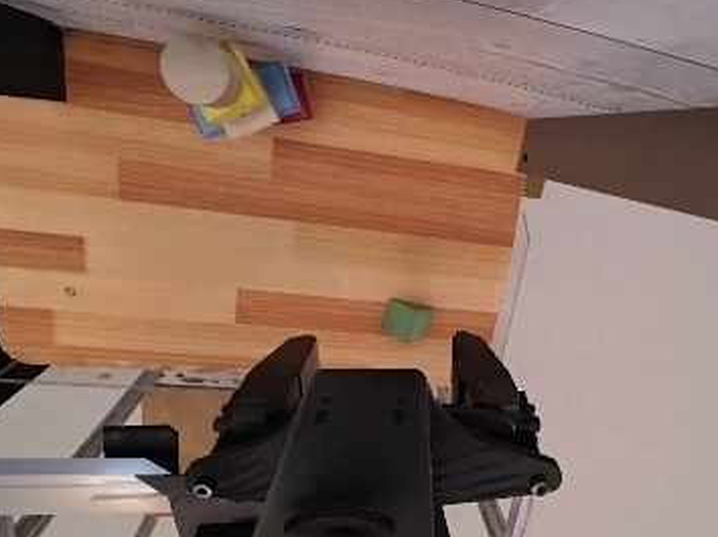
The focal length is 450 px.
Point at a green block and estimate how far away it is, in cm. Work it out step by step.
Location: (400, 323)
Opposite edges: (385, 314), (427, 327)
Size in pixels = √((427 - 385)² + (327 - 314)²) = 44 px
Physical size ≈ 3.7 cm
Depth = focal length × physical size / size in pixels = 450 × 3.7 / 44 = 37.8 cm
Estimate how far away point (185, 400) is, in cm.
77.7
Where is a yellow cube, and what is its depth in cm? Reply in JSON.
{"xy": [216, 116], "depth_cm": 22.7}
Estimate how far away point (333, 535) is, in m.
0.069
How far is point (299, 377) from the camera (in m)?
0.145
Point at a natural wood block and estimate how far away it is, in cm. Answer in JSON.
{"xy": [250, 120], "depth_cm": 25.7}
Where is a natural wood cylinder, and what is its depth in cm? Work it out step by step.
Location: (218, 80)
Opposite edges: (186, 103), (216, 44)
Size in pixels = √((216 - 186)² + (103 - 44)²) = 66 px
Physical size ≈ 2.8 cm
Depth = focal length × physical size / size in pixels = 450 × 2.8 / 66 = 19.1 cm
